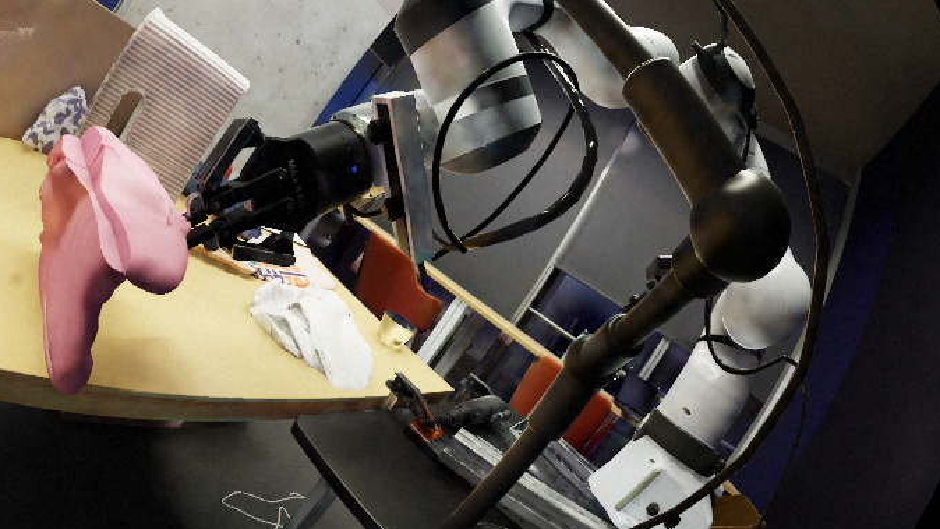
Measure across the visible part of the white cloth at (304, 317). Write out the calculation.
Actual size: about 20.7 cm
Opposite edges: (261, 286), (372, 368)
Size in pixels = sqrt((372 - 261)^2 + (368 - 286)^2) = 138 px
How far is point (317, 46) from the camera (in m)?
1.088
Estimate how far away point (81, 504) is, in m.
0.483
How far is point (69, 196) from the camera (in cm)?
19.5
